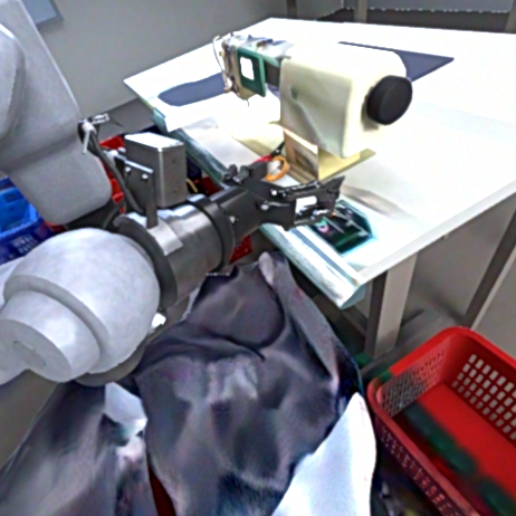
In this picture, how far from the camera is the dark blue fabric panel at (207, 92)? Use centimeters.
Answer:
125.8 cm
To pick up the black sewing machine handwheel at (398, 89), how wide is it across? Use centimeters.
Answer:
7.1 cm
